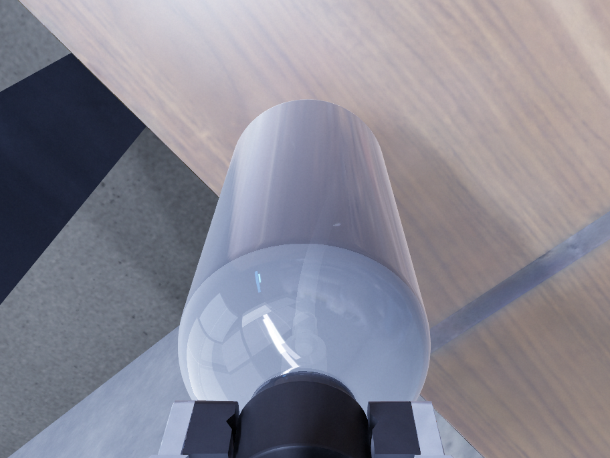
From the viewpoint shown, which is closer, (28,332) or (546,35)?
(546,35)

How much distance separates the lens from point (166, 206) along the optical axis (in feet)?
4.41

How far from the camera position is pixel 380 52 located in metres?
0.33

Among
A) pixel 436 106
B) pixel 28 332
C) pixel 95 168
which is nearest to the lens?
pixel 436 106

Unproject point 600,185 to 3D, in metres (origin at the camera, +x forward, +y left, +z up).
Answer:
(0.361, -0.182, 0.027)

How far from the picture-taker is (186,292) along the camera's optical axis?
1451mm

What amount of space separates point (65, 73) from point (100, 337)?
89.8 centimetres

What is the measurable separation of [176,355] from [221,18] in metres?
1.15

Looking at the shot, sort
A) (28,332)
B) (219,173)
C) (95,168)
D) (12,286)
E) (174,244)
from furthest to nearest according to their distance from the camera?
(28,332), (174,244), (95,168), (12,286), (219,173)

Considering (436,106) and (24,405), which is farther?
(24,405)

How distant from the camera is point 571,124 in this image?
1.129ft

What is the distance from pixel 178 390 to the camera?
1233 millimetres

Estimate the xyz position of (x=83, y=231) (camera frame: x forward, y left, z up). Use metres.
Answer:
(1.378, 0.510, -0.005)

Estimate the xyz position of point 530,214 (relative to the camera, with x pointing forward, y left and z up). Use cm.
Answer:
(37.2, -14.2, 0.9)

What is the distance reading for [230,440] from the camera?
0.414 ft

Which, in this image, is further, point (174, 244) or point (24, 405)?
point (24, 405)

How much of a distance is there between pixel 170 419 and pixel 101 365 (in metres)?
1.55

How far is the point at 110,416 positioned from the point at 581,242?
1275mm

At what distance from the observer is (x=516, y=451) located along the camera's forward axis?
1.536 ft

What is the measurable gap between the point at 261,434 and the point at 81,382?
1.62m

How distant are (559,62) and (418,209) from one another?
11.5 cm

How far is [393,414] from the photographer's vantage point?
0.13 meters

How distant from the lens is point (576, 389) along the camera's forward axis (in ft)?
1.44
